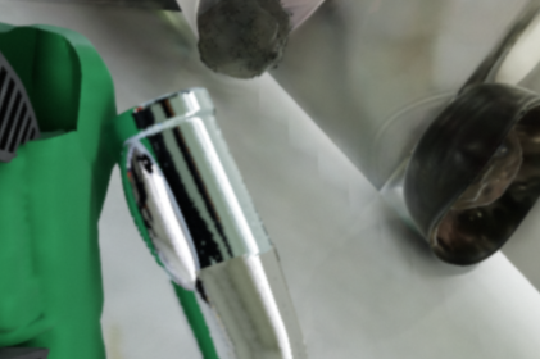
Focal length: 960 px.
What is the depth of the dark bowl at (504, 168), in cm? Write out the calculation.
Physical span: about 10.1 cm
Opposite edges: (428, 240), (533, 91)
Span in the image = sqrt((533 - 428)^2 + (240 - 91)^2) = 182 px
Depth = focal length * physical span / span in the image = 960 * 10.1 / 182 = 53.3 cm
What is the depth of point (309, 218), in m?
0.51
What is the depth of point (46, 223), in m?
0.17
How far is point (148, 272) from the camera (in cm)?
40.1
